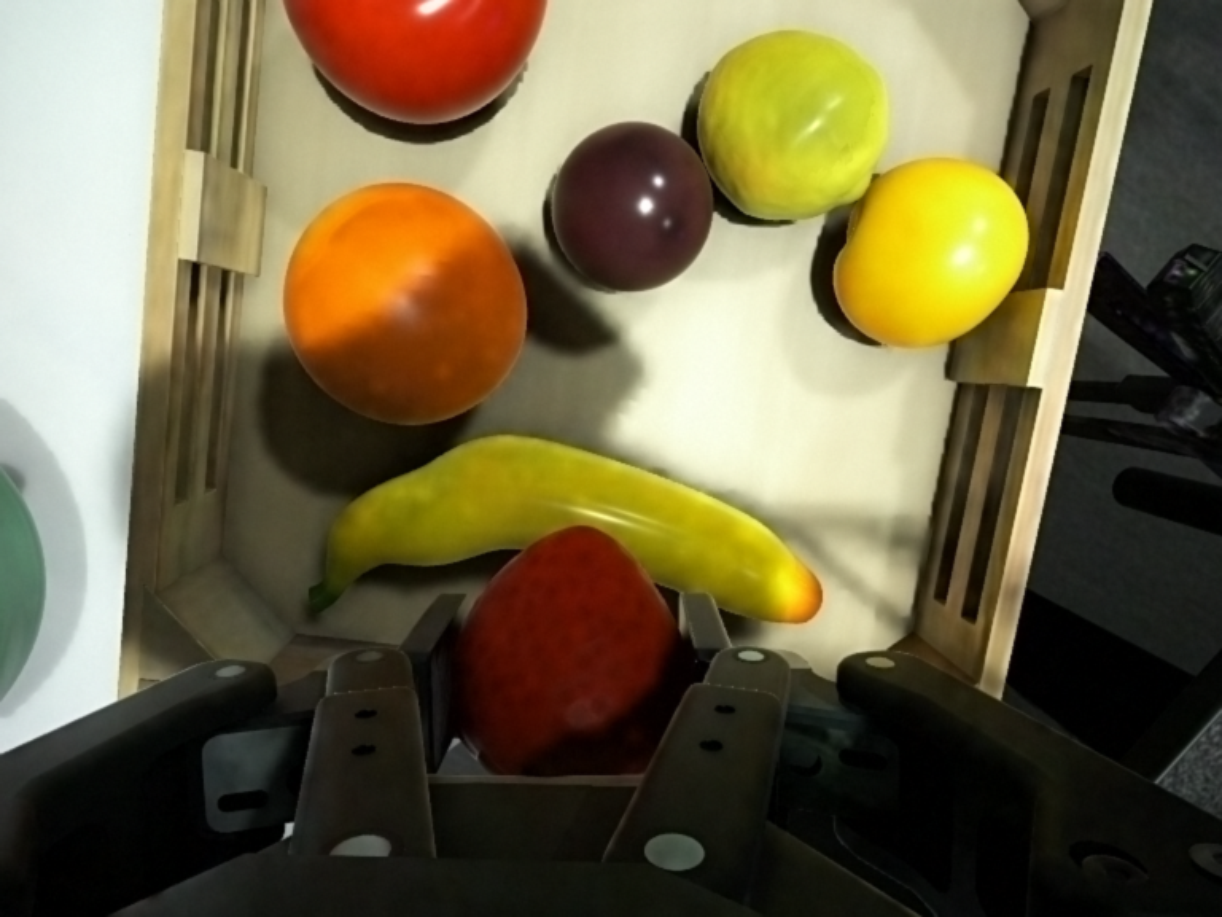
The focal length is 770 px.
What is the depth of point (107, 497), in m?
0.283
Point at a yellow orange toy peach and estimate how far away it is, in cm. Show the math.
Pixel: (931, 285)
Opposite edges: (848, 226), (1014, 282)
Size in pixels = sqrt((1014 - 848)**2 + (282 - 226)**2) = 175 px
Actual size ~ 5.4 cm
Distance from the camera = focal length * actual size / size in pixels = 770 * 5.4 / 175 = 23.8 cm
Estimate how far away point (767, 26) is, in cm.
26.9
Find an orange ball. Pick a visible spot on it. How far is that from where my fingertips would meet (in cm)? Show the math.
Where the fingertips would meet: at (574, 636), depth ~ 16.5 cm
Orange ball: at (446, 292), depth ~ 20.9 cm
Forward = object depth - fingertip depth = 20.9 - 16.5 = 4.4 cm
Right of the fingertips ~ -3.7 cm
Down from the fingertips ~ -8.3 cm
Total distance = sqrt(forward**2 + right**2 + down**2) = sqrt(4.4**2 + (-3.7)**2 + (-8.3)**2) = 10.1 cm
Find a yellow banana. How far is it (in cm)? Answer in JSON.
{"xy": [635, 508], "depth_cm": 25.2}
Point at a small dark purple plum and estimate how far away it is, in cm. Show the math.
Pixel: (607, 215)
Opposite edges: (632, 120), (632, 291)
Size in pixels = 291 - 120 = 171 px
Actual size ~ 5.0 cm
Distance from the camera = focal length * actual size / size in pixels = 770 * 5.0 / 171 = 22.5 cm
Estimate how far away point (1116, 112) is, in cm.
23.3
